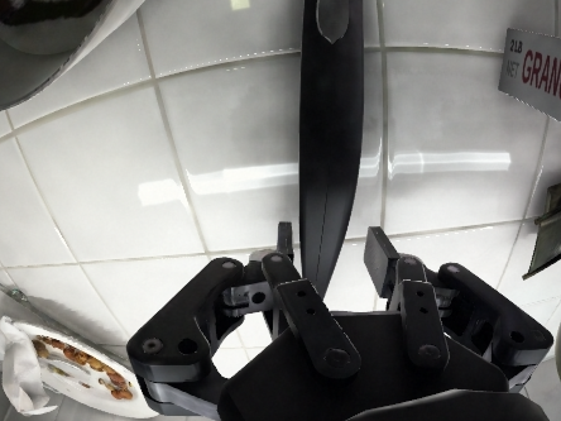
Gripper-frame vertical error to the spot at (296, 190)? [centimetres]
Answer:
Up by 2.5 centimetres
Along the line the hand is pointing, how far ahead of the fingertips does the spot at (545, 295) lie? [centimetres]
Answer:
3.1 centimetres
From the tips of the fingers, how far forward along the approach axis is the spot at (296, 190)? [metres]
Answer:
0.012 metres
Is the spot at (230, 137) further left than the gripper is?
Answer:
Yes
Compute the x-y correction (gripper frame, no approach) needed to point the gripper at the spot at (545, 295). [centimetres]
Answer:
Right by 23.3 centimetres and down by 7.8 centimetres
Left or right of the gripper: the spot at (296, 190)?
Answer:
Left
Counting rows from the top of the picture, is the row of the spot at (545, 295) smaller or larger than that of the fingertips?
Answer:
Larger
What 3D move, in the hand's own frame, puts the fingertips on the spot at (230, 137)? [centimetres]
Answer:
Left by 5.2 centimetres, up by 5.5 centimetres and forward by 0.6 centimetres
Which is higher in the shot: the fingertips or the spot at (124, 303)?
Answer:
The fingertips
